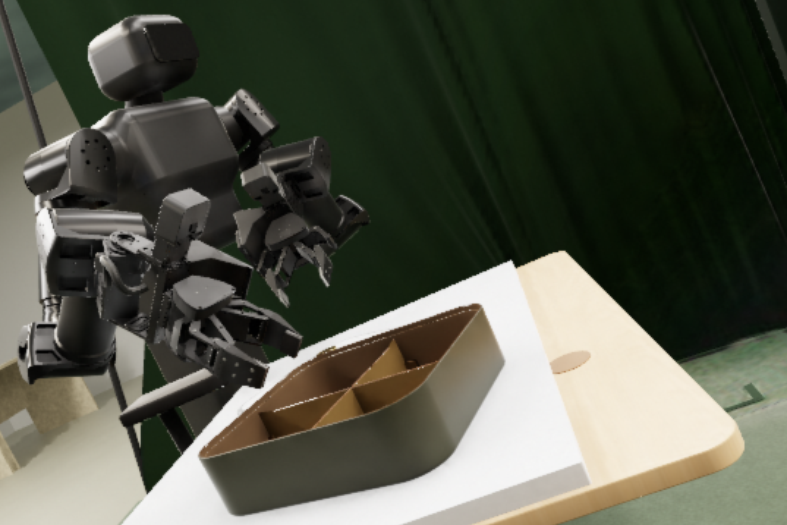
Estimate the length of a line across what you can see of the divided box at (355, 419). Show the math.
Real span ≈ 29.7 cm
Endpoints: (206, 472), (500, 370)
Apparent span = sqrt((500 - 206)^2 + (472 - 370)^2) = 311 px
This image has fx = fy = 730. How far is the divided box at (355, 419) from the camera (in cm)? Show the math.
Depth = focal length * real span / apparent span = 730 * 29.7 / 311 = 69.7 cm
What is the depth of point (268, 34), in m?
2.15
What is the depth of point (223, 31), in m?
2.19
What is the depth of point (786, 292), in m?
1.85
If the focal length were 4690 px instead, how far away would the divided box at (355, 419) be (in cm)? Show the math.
Depth = focal length * real span / apparent span = 4690 * 29.7 / 311 = 447.9 cm
